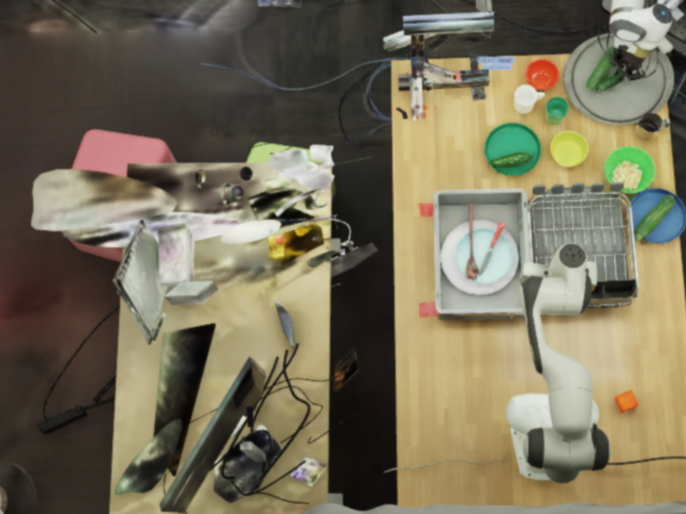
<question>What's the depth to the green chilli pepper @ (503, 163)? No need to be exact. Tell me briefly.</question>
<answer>The depth at the green chilli pepper @ (503, 163) is 13ft.</answer>
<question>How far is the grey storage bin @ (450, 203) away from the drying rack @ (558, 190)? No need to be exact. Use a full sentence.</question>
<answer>The actual distance between the grey storage bin @ (450, 203) and the drying rack @ (558, 190) is close to 1ft.</answer>
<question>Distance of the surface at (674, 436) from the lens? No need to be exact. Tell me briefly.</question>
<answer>The depth of the surface at (674, 436) is 12ft.</answer>
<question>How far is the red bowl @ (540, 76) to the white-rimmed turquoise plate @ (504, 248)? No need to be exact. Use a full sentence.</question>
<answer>The vector from the red bowl @ (540, 76) to the white-rimmed turquoise plate @ (504, 248) has a length of 2ft.</answer>
